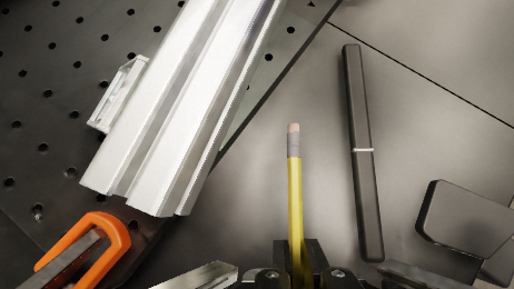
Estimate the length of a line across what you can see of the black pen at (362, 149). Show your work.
Real span: about 13.3 cm
Endpoints: (353, 43), (373, 263)
Span in the image = sqrt((373 - 353)^2 + (263 - 43)^2) = 221 px
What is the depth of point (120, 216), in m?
0.143
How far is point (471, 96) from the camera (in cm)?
16.9
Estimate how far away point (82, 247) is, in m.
0.122
